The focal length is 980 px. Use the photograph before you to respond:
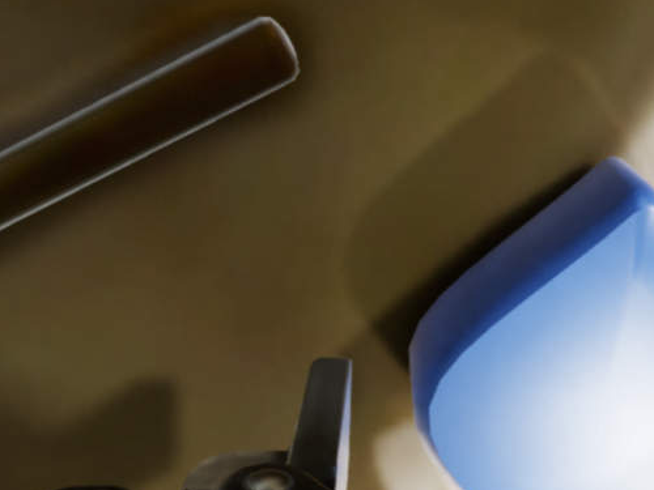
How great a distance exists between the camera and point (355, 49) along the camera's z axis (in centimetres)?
18.7

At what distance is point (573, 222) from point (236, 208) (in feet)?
0.220

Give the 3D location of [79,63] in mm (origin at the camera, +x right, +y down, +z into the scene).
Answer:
(-48, -35, 192)

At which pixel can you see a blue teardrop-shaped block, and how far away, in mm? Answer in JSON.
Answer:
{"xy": [608, 401], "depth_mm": 172}

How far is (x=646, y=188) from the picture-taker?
6.47 inches

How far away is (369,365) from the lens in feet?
0.680

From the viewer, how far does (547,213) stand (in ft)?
0.611

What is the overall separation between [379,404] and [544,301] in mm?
56

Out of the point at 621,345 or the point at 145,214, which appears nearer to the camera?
the point at 621,345

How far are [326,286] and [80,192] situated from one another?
5.3 cm

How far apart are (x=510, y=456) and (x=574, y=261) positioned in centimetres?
3.8

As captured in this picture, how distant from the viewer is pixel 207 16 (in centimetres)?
18.7

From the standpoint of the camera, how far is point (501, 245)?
19.1 cm

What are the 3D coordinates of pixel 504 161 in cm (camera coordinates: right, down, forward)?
(3.5, -1.7, 19.3)

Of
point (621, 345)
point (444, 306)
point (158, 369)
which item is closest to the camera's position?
point (621, 345)

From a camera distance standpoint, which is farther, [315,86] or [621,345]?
[315,86]

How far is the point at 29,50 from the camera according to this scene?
0.192 metres

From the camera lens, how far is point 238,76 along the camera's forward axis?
17.7cm
